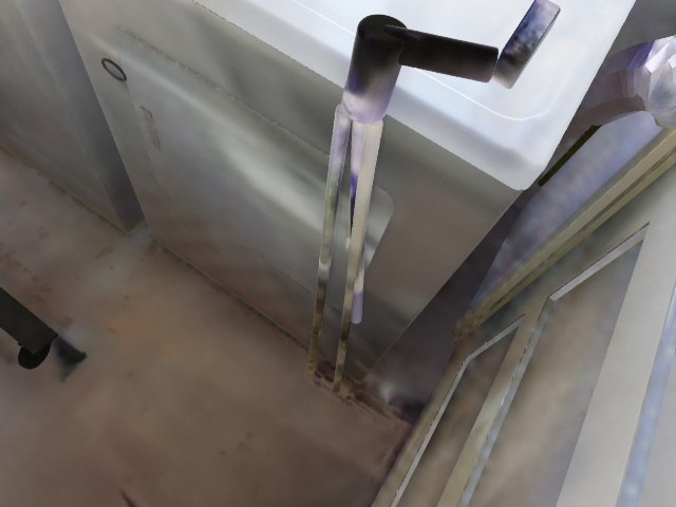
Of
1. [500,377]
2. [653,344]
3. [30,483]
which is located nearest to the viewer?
[653,344]

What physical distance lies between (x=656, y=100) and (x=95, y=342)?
1272 millimetres

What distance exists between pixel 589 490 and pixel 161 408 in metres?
1.010

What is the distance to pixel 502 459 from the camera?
1.962 ft

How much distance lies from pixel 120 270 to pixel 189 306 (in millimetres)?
223

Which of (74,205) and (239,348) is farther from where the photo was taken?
(74,205)

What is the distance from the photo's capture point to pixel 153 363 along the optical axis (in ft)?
3.872

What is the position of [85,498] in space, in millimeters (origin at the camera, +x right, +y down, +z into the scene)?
(-563, 544, 1021)

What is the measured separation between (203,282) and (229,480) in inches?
20.51

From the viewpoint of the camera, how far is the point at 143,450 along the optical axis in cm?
108.3

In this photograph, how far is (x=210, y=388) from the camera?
3.847ft

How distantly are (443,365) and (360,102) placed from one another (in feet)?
3.301

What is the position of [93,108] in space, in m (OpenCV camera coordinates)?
(-0.510, -0.303, 0.956)

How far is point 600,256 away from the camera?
67.8 cm

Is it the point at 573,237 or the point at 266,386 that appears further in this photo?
the point at 266,386

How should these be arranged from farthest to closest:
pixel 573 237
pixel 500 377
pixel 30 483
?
pixel 30 483, pixel 573 237, pixel 500 377

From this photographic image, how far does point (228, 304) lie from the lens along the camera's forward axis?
1287 millimetres

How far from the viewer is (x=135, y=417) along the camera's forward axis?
111.4 centimetres

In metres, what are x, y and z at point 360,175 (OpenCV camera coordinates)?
(0.026, -0.090, 0.532)

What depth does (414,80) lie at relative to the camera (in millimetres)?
469

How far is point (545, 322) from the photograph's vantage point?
763mm

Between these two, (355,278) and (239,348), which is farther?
(239,348)

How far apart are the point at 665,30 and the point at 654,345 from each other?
934 millimetres
